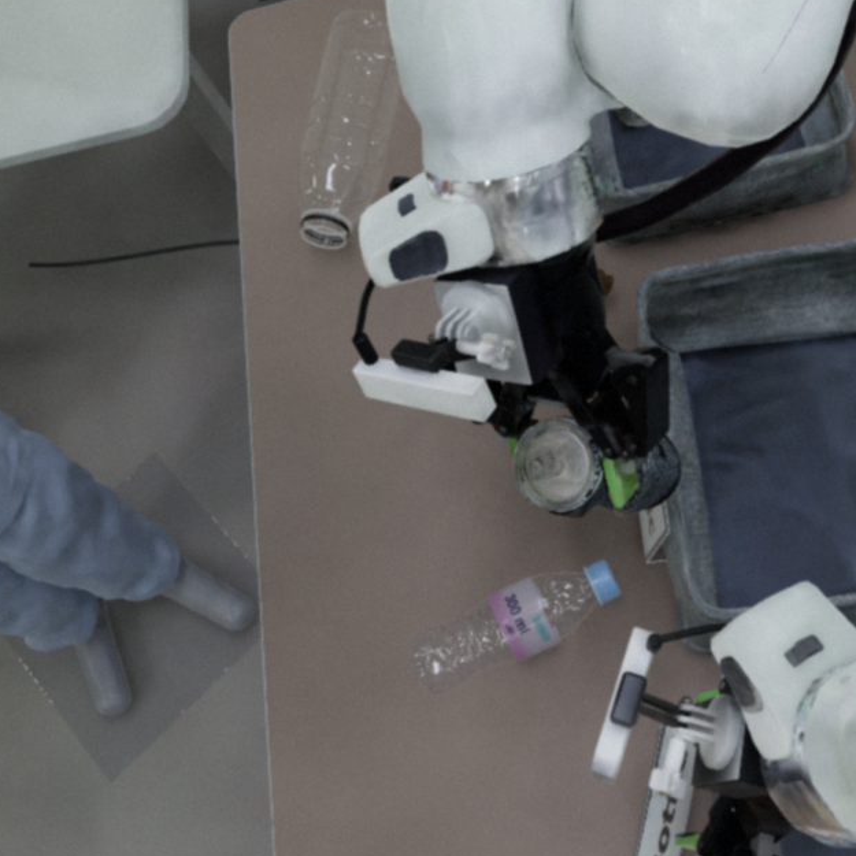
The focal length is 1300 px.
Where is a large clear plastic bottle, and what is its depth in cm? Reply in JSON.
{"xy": [349, 132], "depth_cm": 115.7}
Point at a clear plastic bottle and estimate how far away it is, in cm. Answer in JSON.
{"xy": [475, 641], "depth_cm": 99.0}
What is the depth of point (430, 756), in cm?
101.6
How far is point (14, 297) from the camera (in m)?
2.360
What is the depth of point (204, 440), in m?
2.162
